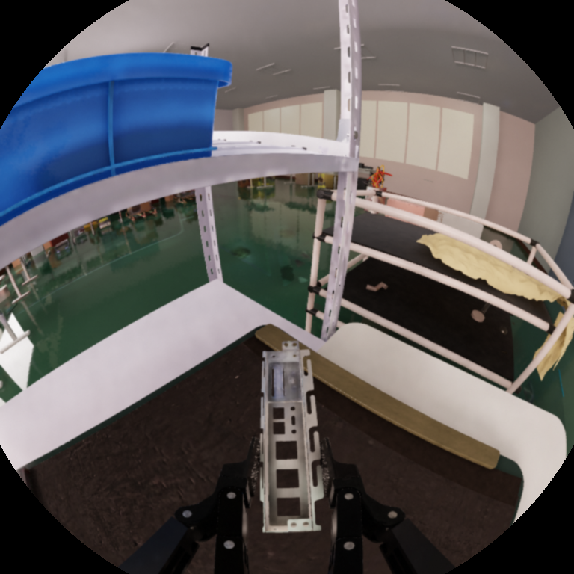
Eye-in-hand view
How far into the scene is the spot at pixel (238, 343), counting from the camera? Use centimetres. Answer in a sentence.
The z-distance from the camera to the spot at pixel (238, 343) is 36.0 cm.
Estimate the distance that separates the spot at pixel (422, 422) and the spot at pixel (113, 418). Use centimetres. Answer in a sentence.
The distance from the spot at pixel (422, 422) to the spot at pixel (113, 418) is 42.6 cm.
Compute the depth difference, the spot at pixel (139, 309) minus the spot at pixel (437, 288). Use centimetres. Answer in a sentence.
The depth offset of the spot at pixel (139, 309) relative to the spot at pixel (437, 288) is 47.8 cm.
Tell me how far into the scene the spot at pixel (346, 279) sits, measured from the camera. Use centimetres. Answer in a sentence.
The spot at pixel (346, 279) sits 102.5 cm from the camera.
Checking: how far is the spot at pixel (80, 386) from my camera right now? Use centimetres. Answer in a sentence.
The estimated depth of the spot at pixel (80, 386) from the camera is 33.5 cm.
